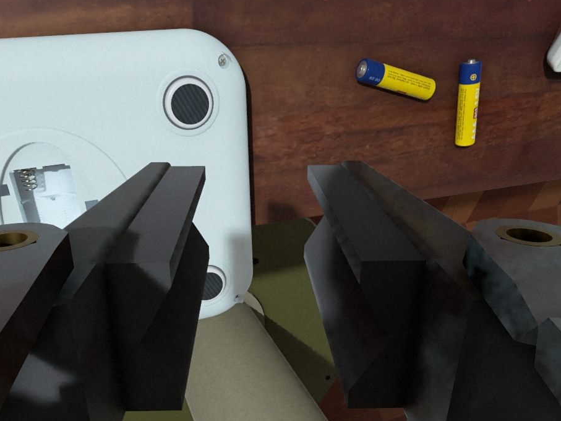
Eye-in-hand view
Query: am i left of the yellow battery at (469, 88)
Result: yep
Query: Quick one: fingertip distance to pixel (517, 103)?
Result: Looks like 24.4 cm.
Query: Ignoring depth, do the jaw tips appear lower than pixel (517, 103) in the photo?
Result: Yep.
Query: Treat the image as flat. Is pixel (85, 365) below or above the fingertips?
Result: In the image, pixel (85, 365) is below the fingertips.
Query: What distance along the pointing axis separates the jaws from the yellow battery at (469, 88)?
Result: 16.4 cm forward.
